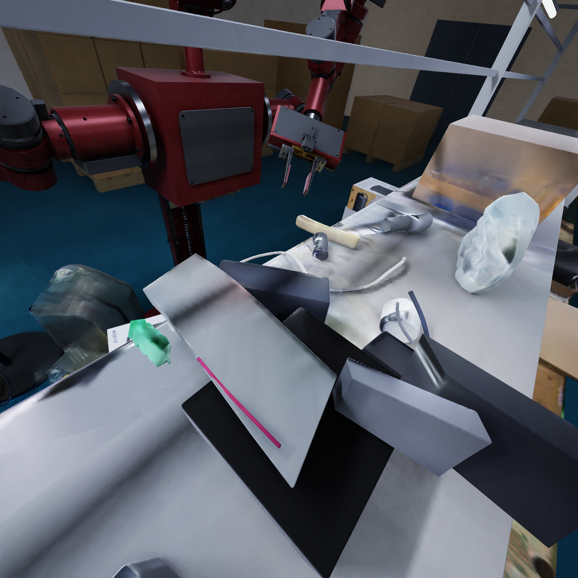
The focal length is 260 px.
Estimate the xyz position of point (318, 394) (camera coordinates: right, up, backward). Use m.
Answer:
(0.020, -0.074, -0.184)

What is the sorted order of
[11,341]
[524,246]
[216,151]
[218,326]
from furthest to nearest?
[11,341] > [216,151] > [524,246] > [218,326]

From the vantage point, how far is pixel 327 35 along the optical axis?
514 millimetres

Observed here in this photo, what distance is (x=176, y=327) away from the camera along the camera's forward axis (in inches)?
8.94

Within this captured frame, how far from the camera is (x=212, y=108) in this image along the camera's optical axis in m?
0.635

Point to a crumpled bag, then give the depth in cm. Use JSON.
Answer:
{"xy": [497, 244], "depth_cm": 40.6}

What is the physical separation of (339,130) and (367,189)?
785mm

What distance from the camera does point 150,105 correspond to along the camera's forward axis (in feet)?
1.889

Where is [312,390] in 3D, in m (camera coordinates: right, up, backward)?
(0.017, -0.072, -0.186)

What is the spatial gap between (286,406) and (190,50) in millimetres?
794

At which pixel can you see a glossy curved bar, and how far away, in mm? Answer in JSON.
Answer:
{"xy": [332, 234], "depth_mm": 509}

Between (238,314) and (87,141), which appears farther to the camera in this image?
(87,141)

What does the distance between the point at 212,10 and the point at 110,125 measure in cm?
33.7

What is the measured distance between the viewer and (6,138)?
1.445 feet

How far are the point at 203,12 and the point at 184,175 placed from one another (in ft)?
1.131

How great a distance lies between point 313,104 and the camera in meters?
0.570

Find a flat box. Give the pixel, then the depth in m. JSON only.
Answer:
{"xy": [192, 307], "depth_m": 0.247}

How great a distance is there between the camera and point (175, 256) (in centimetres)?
112.4

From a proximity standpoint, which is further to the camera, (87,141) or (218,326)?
(87,141)

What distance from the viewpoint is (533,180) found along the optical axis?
559 millimetres
